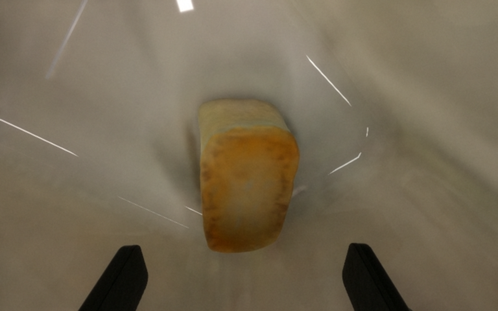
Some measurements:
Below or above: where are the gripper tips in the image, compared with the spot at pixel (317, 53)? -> In the image, the gripper tips are below the spot at pixel (317, 53).
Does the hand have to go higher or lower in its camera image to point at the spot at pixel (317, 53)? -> In my own camera frame, to point at the spot at pixel (317, 53) I have to go up.
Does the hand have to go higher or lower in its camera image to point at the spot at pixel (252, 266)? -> In my own camera frame, to point at the spot at pixel (252, 266) I have to go down.
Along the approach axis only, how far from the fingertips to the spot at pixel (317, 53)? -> The spot at pixel (317, 53) lies ahead of the gripper tips, along the gripper axis, by 5.4 centimeters.
